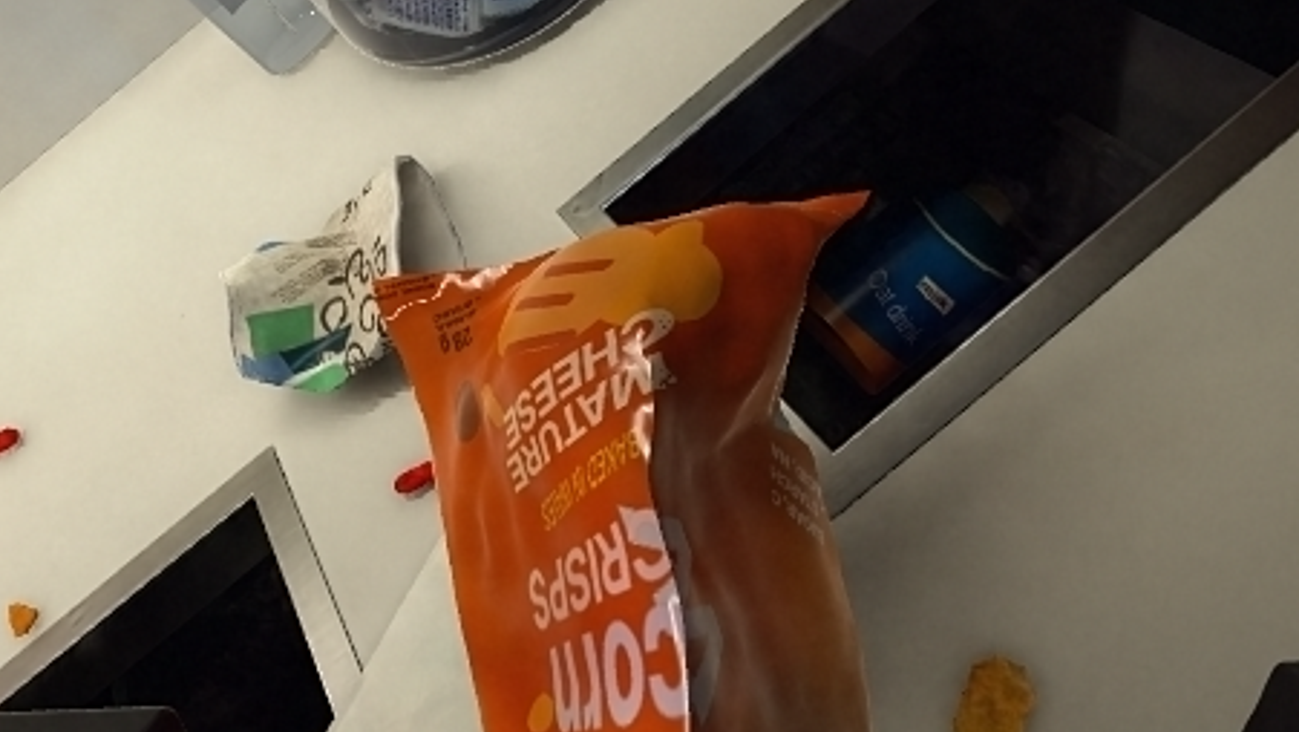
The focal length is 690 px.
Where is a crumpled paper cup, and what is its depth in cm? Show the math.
Position in the image: (396, 217)
Edge pixels: (233, 359), (448, 215)
Size in the image = √((448 - 233)² + (359 - 215)²) = 259 px
True size ≈ 12.0 cm
Depth = focal length × true size / size in the image = 690 × 12.0 / 259 = 32.0 cm
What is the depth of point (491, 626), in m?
0.150
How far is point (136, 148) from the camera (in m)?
0.475
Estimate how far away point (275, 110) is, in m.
0.440
